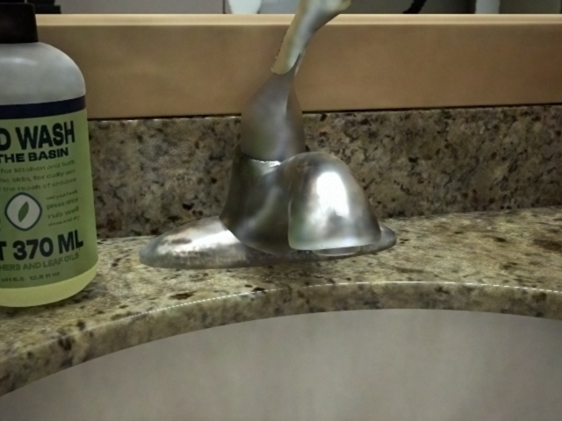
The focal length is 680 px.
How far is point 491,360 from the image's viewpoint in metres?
0.410

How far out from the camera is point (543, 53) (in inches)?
19.14

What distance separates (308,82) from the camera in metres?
0.452

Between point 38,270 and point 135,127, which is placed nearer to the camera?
point 38,270

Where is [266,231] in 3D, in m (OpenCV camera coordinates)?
(-0.008, 0.012, 0.382)

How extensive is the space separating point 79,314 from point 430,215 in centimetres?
27.0

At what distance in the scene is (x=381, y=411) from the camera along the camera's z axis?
1.398 ft

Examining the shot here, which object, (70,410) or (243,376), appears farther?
(243,376)

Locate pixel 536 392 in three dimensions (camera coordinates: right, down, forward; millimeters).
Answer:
(150, 107, 400)

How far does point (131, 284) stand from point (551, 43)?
33.7cm

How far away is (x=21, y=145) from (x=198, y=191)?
0.512 feet

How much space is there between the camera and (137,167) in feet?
1.448

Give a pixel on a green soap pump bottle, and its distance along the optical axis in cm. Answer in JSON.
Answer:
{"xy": [3, 121], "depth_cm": 30.9}

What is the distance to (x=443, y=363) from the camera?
1.371 feet

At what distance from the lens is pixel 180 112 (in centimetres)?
43.8

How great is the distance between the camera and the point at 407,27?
1.499 ft

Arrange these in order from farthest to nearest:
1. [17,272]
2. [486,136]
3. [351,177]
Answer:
[486,136] → [17,272] → [351,177]

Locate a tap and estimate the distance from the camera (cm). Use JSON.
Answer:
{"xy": [265, 217], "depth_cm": 36.8}

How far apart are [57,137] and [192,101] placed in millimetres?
129
